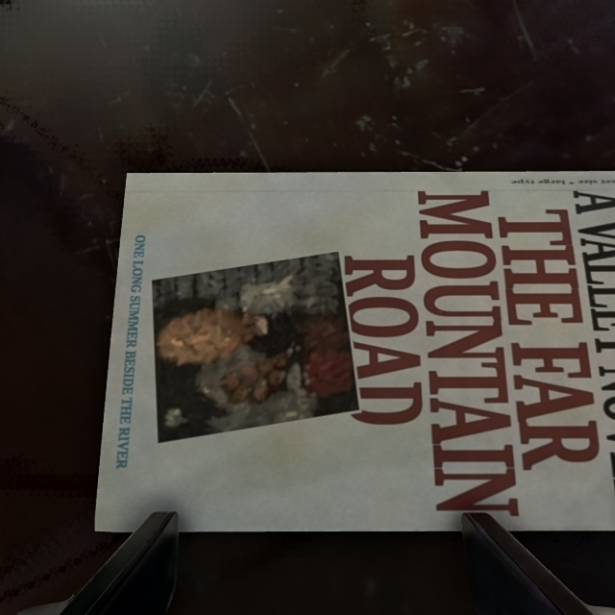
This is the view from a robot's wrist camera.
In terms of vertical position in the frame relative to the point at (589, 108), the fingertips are further down.
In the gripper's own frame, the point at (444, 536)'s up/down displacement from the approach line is 0.005 m down.
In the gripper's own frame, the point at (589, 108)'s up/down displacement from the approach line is 0.149 m up.
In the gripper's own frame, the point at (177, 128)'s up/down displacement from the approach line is 0.141 m up.
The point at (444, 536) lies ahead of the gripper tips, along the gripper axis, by 0.008 m.
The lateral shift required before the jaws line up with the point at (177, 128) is 0.054 m left.
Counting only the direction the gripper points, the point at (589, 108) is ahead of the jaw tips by 0.010 m.
